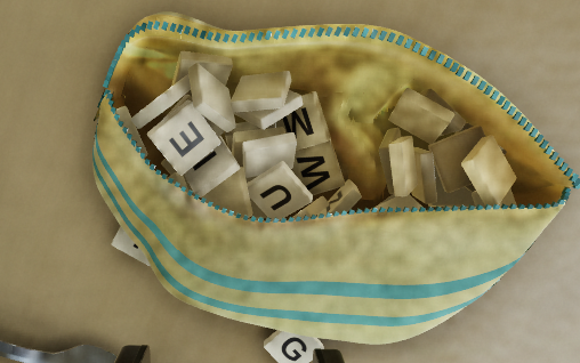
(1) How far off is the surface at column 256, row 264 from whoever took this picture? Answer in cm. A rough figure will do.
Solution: 18 cm.
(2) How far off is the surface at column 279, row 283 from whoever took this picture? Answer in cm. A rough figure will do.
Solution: 18 cm.
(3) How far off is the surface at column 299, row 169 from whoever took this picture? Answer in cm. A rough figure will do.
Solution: 21 cm.
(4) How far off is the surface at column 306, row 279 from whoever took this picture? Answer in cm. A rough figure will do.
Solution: 18 cm.
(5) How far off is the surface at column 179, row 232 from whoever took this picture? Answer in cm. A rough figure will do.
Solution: 18 cm.
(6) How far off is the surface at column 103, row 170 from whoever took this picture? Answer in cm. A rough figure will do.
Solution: 18 cm.
